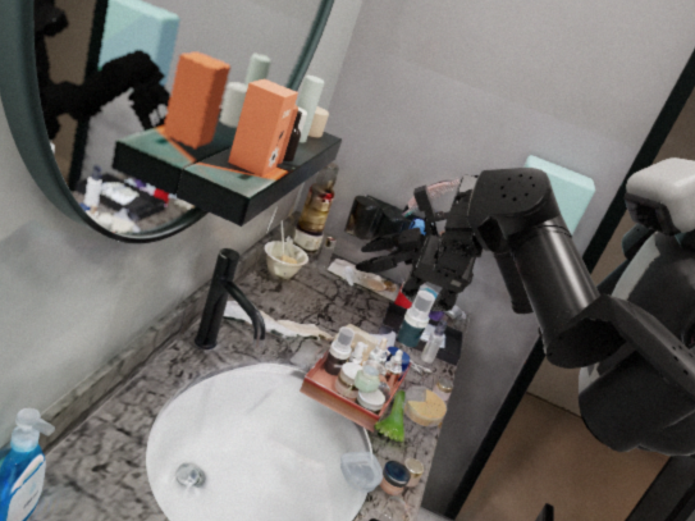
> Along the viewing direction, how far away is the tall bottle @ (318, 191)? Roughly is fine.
About 1.7 m
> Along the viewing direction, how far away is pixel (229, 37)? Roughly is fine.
About 0.9 m
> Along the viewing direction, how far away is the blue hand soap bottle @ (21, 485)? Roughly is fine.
About 0.8 m
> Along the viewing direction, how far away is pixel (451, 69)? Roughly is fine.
About 1.5 m
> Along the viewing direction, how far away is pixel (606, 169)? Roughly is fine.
About 1.5 m
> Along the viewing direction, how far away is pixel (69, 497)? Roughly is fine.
About 0.9 m
